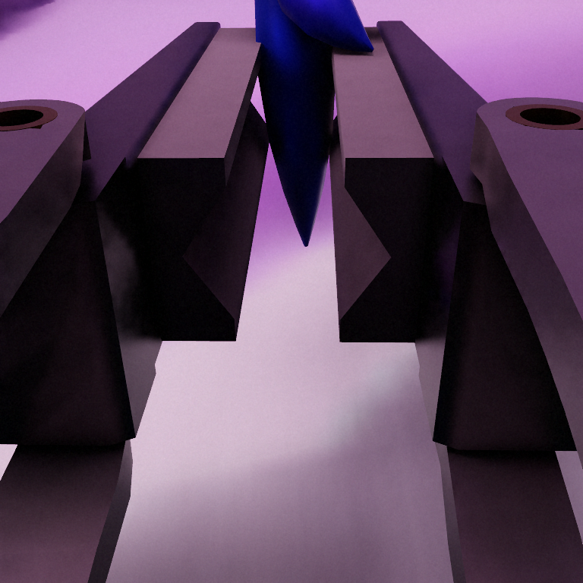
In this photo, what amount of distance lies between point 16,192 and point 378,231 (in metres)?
0.03

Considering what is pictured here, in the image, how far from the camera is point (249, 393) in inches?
5.54

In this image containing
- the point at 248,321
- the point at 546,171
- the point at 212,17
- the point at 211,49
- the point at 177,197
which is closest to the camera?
the point at 546,171

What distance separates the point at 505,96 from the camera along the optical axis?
0.17m

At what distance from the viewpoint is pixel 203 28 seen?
0.347 feet

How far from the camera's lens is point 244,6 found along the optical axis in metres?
0.23

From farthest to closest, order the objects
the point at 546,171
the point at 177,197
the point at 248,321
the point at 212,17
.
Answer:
the point at 212,17, the point at 248,321, the point at 177,197, the point at 546,171

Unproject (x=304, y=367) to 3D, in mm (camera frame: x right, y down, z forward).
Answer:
(3, 16, 141)

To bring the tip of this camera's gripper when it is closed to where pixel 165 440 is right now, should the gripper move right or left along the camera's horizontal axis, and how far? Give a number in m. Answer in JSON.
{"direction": "left", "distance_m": 0.027}

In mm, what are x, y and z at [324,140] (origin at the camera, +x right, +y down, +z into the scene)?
(5, -24, 107)

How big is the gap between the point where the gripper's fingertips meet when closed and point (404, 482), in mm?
71

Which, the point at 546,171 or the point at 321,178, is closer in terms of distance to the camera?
the point at 546,171

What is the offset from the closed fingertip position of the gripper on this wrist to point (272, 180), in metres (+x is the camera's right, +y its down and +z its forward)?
(-0.006, 0.005, 0.063)

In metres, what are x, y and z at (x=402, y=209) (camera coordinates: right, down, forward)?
(0.010, -0.007, 0.060)

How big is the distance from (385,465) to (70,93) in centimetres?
16.8

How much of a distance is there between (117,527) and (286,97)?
6.7 cm

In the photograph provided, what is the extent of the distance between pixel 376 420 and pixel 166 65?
7.6 centimetres

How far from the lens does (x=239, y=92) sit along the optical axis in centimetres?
7.6

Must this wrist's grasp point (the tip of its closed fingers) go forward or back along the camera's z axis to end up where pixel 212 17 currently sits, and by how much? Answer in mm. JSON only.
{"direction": "forward", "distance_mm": 117}

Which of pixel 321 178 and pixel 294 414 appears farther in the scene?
pixel 294 414

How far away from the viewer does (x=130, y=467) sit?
0.199ft

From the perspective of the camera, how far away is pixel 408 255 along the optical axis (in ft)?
0.21

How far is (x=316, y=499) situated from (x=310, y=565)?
0.037ft

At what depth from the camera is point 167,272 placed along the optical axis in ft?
0.21

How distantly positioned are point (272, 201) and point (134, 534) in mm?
85

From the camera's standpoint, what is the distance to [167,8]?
0.24 m

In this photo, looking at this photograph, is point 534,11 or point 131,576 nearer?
point 131,576
